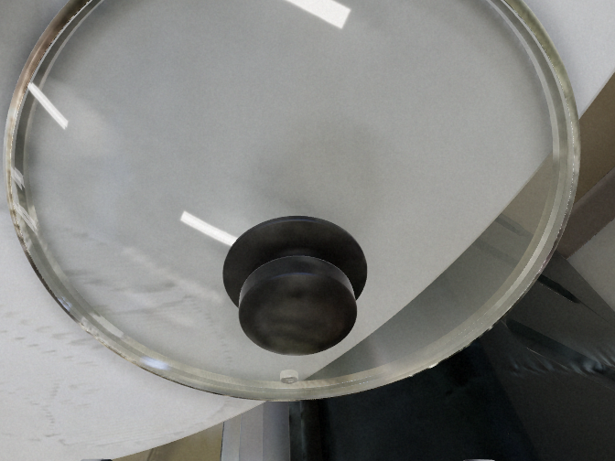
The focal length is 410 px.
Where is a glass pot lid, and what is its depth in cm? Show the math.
Pixel: (378, 192)
Endpoints: (2, 153), (580, 153)
Size in the image = 580 - 2 = 578 px
True size ~ 22.5 cm
Distance = focal length * true size / size in the image = 410 * 22.5 / 578 = 16.0 cm
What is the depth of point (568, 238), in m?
1.047
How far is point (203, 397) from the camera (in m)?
0.274
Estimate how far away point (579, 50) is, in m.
0.154
